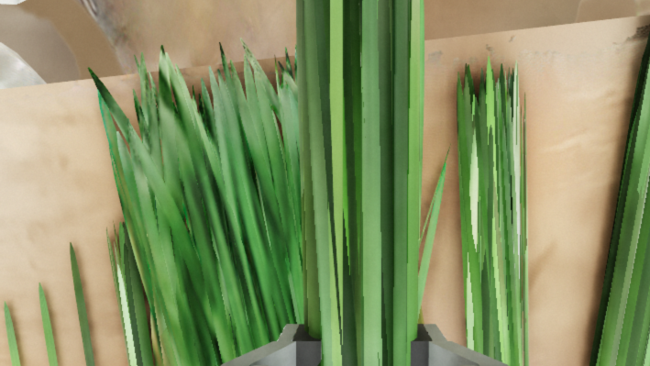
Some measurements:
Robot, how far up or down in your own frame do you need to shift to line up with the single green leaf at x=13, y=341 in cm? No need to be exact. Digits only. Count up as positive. -4
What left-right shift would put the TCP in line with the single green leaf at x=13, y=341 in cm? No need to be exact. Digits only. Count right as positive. -23
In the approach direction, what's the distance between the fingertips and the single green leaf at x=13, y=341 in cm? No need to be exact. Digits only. 9
